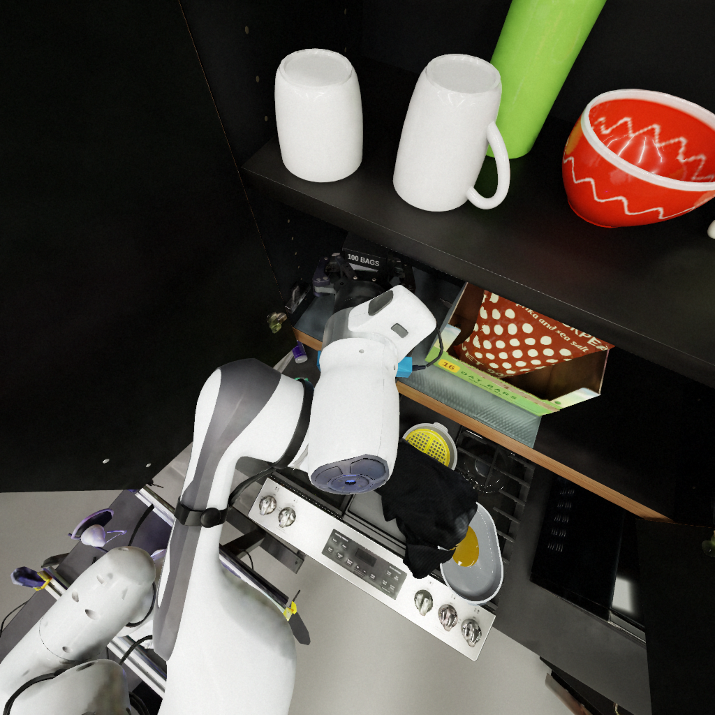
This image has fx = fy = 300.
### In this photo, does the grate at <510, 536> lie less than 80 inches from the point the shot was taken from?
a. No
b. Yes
b.

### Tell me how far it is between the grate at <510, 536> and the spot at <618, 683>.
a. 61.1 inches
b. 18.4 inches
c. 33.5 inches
b.

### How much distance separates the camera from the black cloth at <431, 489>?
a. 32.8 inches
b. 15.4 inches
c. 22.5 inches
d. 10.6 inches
a.

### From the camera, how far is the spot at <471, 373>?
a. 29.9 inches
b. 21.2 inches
b.

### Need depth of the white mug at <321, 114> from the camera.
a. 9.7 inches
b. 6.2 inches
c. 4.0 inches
a.

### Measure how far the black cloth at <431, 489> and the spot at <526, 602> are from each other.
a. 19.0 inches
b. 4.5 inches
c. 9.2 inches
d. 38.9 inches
a.

